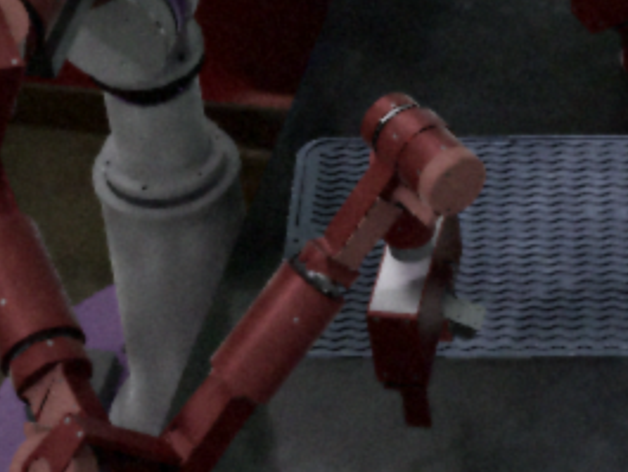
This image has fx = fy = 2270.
I'd like the distance from the camera to point 415,157.
~1.75 meters.

How far off is point 131,254 from point 430,444?
~0.57 meters.

Of point 131,254 and point 434,290, which lies nearer to the camera?
Point 434,290.

How far away from the viewer does point 93,337 sit?
~2.89 meters.

How far away from the viewer does point 558,55 sit?
~2.41 meters.

What distance is point 430,444 from the camera at?
~2.04 meters.

How much distance separates the camera from point 342,198?
~2.28 meters.

